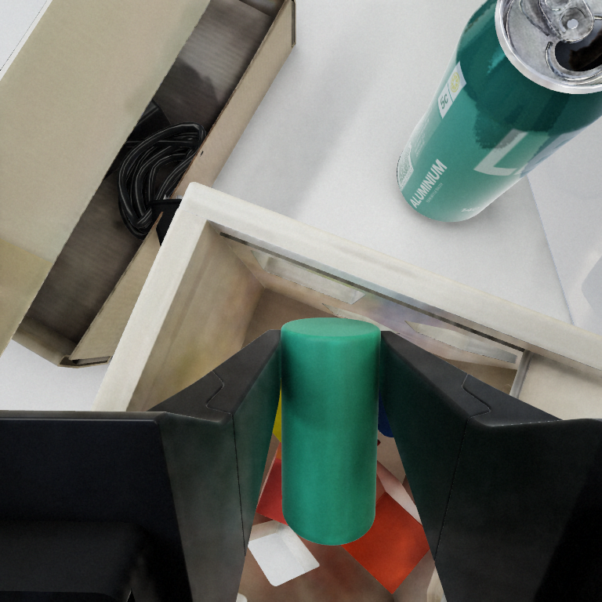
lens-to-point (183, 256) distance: 9.1 cm.
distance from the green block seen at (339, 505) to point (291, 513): 1.6 cm.
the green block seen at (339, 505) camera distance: 9.5 cm.
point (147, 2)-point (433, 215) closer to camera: Point (147, 2).
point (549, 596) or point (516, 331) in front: Point (549, 596).
